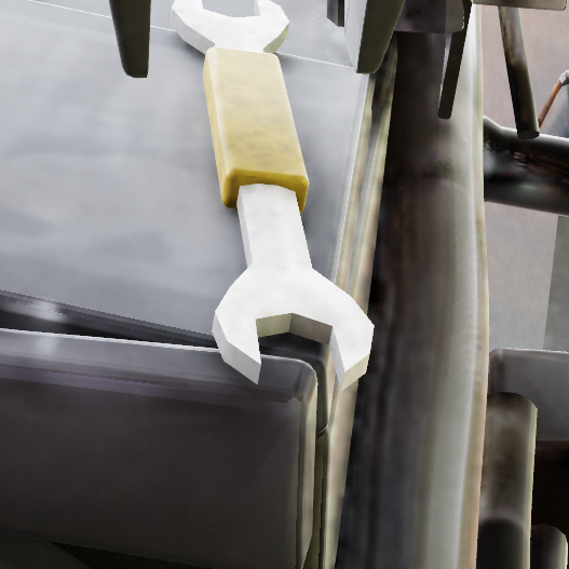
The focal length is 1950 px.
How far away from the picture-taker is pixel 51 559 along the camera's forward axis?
0.266 metres

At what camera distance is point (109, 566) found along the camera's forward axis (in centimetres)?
26.9

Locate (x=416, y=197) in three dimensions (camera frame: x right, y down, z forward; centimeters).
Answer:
(2.4, -1.6, 35.3)

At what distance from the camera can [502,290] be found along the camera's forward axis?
1.229 metres

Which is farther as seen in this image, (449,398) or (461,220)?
(461,220)

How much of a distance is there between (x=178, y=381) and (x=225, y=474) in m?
0.014

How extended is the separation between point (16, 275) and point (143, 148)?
0.152 ft

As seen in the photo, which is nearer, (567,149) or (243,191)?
(243,191)

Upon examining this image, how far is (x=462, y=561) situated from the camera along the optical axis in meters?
0.298

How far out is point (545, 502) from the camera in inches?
14.75

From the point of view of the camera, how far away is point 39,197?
10.83 inches

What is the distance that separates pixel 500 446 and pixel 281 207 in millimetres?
97

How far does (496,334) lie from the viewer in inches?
49.06

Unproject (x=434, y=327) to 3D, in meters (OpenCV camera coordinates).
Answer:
(0.026, 0.007, 0.331)

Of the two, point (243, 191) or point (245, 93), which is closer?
point (243, 191)

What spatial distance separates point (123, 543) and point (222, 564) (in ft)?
0.043

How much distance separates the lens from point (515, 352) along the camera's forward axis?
0.400 metres
